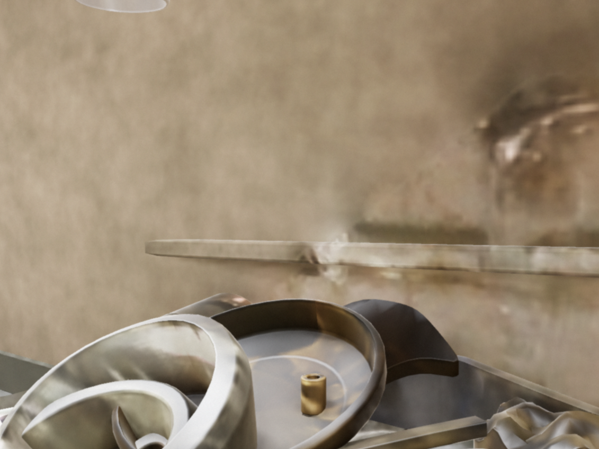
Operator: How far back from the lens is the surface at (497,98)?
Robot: Roughly 0.413 meters
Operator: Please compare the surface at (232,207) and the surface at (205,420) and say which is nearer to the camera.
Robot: The surface at (205,420)
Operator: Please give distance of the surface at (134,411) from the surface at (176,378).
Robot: Roughly 0.023 meters
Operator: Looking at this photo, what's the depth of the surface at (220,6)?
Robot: Roughly 0.551 meters
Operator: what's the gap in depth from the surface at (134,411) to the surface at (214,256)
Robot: Roughly 0.290 meters
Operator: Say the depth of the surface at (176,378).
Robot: Roughly 0.291 meters
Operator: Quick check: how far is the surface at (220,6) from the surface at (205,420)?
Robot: Roughly 0.404 meters
